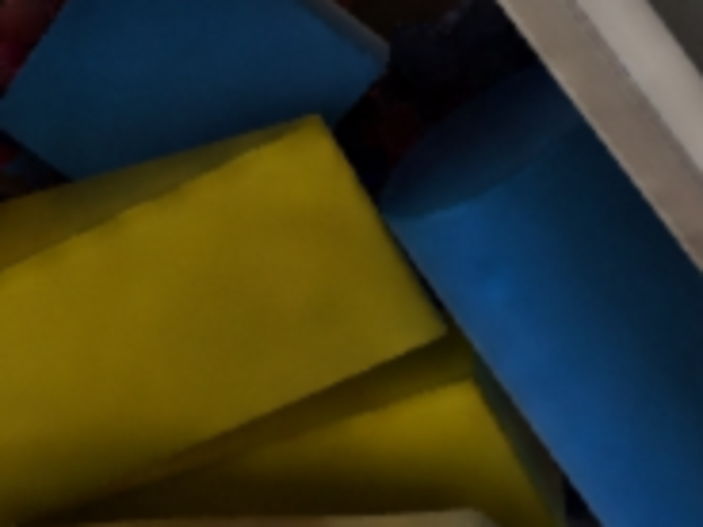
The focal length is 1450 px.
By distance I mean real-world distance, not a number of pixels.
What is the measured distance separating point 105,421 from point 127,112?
0.03 metres

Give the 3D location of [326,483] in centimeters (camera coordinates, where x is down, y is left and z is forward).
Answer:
(2.5, 0.3, 16.8)

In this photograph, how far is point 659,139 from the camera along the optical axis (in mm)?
108

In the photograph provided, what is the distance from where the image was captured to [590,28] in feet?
0.34

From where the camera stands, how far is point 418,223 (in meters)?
0.14

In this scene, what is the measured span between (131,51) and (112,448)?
1.76 inches

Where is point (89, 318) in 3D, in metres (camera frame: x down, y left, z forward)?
(0.006, 0.028, 0.153)

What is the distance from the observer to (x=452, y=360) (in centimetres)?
16.2

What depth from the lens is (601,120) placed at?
0.11 meters

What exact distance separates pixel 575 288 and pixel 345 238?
0.95 inches

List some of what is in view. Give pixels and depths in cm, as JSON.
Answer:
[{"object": "yellow block", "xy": [55, 353], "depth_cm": 15.6}, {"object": "blue block", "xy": [200, 17], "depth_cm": 14.5}]

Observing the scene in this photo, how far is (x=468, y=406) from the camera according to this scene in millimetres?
161

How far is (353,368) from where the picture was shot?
0.16m

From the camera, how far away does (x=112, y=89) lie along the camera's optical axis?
0.501ft
